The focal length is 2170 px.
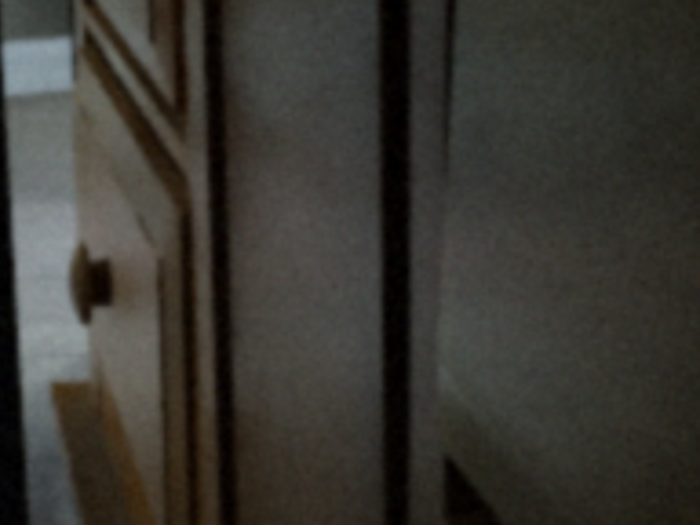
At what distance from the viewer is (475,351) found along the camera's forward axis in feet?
1.40

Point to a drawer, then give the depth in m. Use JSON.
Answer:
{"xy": [133, 308], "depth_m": 1.070}

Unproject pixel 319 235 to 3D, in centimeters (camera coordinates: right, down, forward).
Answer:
(-0.9, -0.8, 64.5)

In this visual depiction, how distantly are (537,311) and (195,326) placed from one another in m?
0.55

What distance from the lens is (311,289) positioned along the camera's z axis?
664 millimetres

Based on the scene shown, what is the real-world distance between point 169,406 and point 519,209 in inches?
22.78

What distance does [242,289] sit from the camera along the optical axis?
0.81 meters

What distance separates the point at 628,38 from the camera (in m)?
0.34

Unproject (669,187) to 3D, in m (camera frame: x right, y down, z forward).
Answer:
(0.047, -0.011, 0.322)

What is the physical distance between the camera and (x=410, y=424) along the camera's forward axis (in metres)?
0.53

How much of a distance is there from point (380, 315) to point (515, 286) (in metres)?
0.13

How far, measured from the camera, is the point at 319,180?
0.64m

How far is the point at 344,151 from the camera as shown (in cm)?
56.1

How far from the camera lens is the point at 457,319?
0.44 meters
